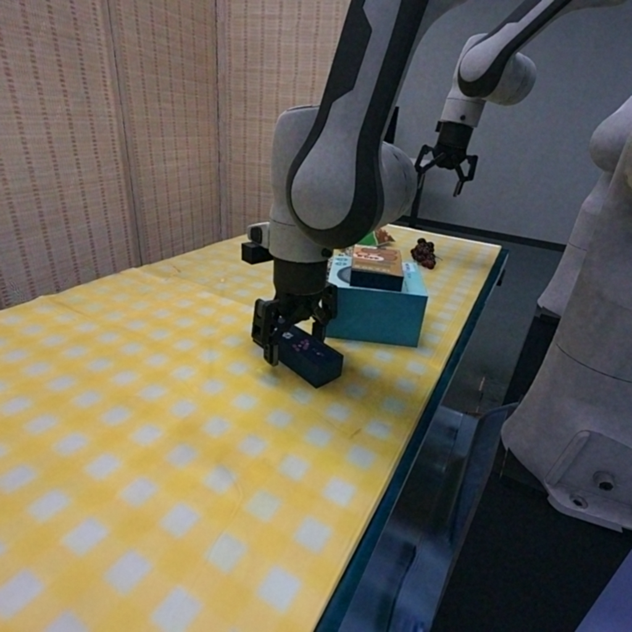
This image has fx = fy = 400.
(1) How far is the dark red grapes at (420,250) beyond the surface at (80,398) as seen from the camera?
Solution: roughly 0.564 m
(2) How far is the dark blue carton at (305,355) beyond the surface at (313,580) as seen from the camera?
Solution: roughly 0.235 m
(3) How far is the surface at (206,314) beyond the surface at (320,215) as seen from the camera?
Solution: roughly 0.364 m
